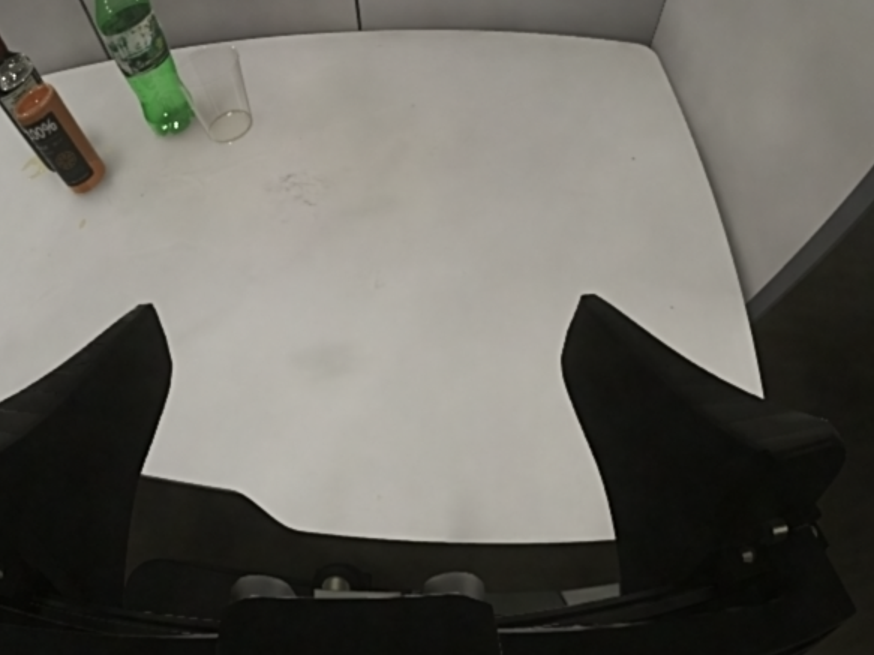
Please report the distance between the lens and the transparent cup. I need it in centimeters. Return JSON.
Answer:
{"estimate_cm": 46.7}
Before approaching the transparent cup, how far must I move horizontally and vertically to be lined up (centimeters)? Return JSON. Count right and down as positive.
Answer:
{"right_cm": -14.5, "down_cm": -0.8}
Estimate the left/right move needed to align the gripper with the point at (x=156, y=246). I need it in centimeters. Return JSON. Use signs: + is right.
Answer:
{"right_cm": -21.6}
What's the along-axis gap between the gripper tips and the point at (x=156, y=246) (centimeters)? Return JSON.
Answer:
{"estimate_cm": 35.1}
How much distance separates the camera from the point at (x=374, y=299) (centimeters)? Return JSON.
Answer:
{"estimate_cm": 44.1}
